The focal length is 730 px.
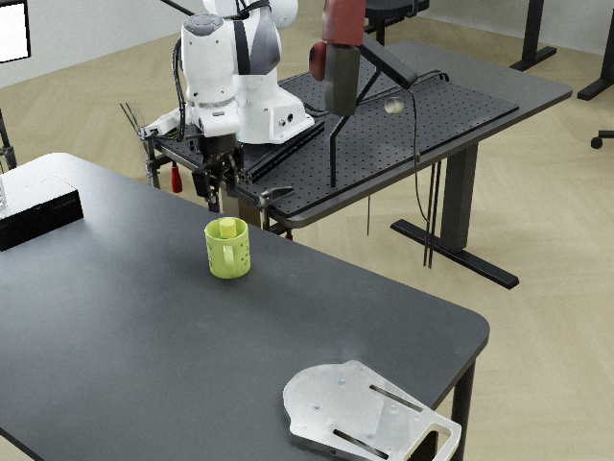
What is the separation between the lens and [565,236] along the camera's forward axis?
291.4 centimetres

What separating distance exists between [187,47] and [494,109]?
115.6cm

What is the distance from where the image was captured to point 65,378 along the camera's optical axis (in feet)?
4.111

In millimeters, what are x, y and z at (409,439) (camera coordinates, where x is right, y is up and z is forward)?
(153, -312, 1098)

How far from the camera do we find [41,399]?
3.983 ft

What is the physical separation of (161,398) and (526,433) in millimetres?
1252

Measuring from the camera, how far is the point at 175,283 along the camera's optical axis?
58.10 inches

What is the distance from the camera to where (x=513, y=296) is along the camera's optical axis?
102.38 inches

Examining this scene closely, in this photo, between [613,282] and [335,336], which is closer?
[335,336]

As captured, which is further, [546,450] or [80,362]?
[546,450]

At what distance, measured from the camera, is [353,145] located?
1.930 metres

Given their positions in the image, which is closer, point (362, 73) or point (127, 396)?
point (127, 396)

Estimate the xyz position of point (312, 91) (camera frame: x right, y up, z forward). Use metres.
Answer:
(0.016, 0.426, 2.255)

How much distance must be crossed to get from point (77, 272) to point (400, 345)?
687 mm

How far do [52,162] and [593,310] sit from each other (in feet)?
5.950

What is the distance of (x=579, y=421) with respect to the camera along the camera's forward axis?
210.4 centimetres

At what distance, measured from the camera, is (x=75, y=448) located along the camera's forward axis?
112.4cm
